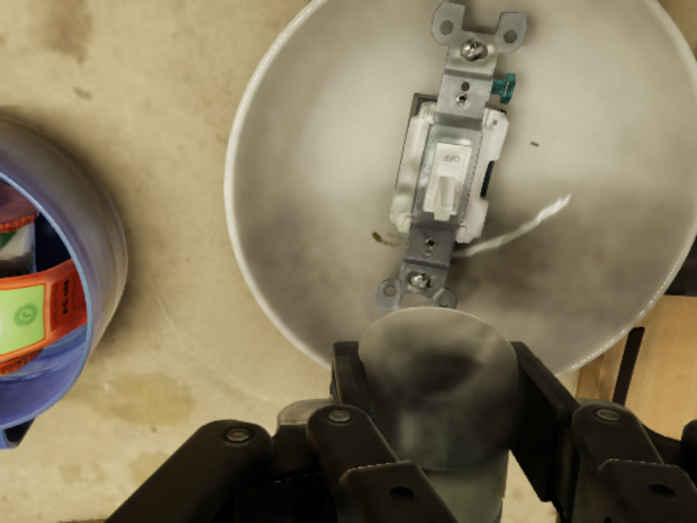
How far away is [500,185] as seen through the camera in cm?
24.1

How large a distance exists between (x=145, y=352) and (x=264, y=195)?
10.1cm

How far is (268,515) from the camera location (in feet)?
0.366

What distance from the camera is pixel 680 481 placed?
0.097 meters

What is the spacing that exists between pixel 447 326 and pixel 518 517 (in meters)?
0.193

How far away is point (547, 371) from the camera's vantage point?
147 millimetres

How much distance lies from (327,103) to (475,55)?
51mm

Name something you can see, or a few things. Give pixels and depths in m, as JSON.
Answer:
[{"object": "thin black strip", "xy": [632, 335], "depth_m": 0.216}, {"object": "light switch", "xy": [454, 171], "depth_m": 0.215}]

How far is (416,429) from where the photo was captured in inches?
5.56

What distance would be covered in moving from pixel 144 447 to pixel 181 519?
0.217 m

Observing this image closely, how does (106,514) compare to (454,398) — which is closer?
(454,398)

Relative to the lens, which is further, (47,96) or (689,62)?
(47,96)

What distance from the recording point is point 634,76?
8.00 inches

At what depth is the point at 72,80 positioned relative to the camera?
230 millimetres

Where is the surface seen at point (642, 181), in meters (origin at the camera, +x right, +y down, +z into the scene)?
(0.095, -0.026, 0.217)

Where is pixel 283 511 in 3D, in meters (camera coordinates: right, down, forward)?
(-0.011, 0.043, 0.113)

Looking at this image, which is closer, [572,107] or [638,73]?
[638,73]

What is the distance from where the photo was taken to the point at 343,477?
0.098 m
